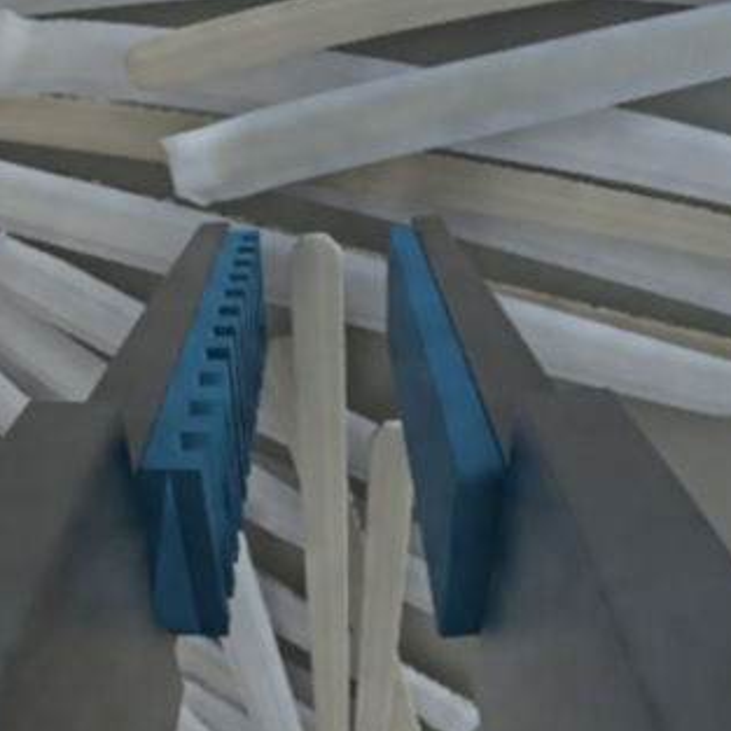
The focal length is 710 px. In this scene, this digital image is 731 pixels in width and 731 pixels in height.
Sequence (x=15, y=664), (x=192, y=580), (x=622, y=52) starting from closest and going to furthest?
(x=15, y=664) < (x=192, y=580) < (x=622, y=52)

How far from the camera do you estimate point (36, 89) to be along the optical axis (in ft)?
0.27

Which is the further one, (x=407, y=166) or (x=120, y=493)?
(x=407, y=166)

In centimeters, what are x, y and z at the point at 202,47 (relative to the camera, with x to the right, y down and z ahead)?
(-2.0, -3.9, 8.0)

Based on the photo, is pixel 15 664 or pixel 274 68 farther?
pixel 274 68

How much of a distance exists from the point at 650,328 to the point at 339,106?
0.194 ft

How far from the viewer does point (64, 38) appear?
0.261 ft

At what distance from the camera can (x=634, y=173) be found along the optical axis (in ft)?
0.31

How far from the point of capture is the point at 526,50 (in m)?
0.08

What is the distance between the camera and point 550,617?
0.03 metres

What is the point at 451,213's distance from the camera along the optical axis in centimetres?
9.7

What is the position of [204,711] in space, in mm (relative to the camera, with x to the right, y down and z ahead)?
(-33, 76, 140)

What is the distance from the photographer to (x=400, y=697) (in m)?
0.14

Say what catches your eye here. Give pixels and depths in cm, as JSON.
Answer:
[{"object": "bare stick", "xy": [309, 339], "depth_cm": 9.6}]

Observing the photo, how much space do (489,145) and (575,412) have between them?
2.44 inches

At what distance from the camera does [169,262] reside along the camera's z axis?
0.09 metres

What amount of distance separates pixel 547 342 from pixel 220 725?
109 millimetres

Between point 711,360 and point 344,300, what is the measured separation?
6.0 cm
